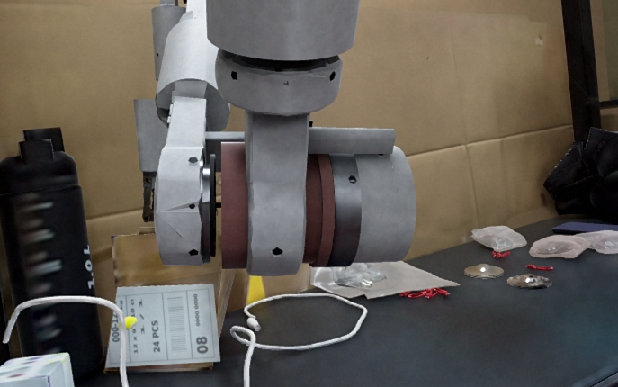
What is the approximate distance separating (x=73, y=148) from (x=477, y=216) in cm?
73.3

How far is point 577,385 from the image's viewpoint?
435 mm

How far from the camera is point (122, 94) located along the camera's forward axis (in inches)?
23.56

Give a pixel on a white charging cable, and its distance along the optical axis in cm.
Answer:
(125,326), 38.1 cm

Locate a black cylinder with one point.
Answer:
(58,267)

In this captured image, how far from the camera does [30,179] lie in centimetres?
46.6

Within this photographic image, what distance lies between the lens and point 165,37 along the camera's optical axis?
48.3cm

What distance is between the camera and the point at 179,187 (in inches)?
8.80

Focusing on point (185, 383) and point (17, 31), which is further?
point (17, 31)

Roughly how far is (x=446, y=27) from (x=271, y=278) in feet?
1.855

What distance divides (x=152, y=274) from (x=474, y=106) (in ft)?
2.282

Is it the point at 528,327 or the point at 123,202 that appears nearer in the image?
the point at 528,327

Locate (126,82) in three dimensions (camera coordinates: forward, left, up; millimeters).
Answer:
(600, 245, 149)

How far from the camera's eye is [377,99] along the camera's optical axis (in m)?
0.816

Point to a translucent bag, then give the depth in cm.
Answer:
(503,242), 85.5 cm

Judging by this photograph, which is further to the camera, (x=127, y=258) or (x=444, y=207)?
(x=444, y=207)

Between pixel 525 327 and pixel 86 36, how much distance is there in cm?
62.7

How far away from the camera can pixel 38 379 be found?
1.143ft

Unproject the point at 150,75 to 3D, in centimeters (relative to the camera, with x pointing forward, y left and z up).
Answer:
(61.6, 21.7, 16.2)

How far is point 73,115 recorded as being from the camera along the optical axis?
1.874ft
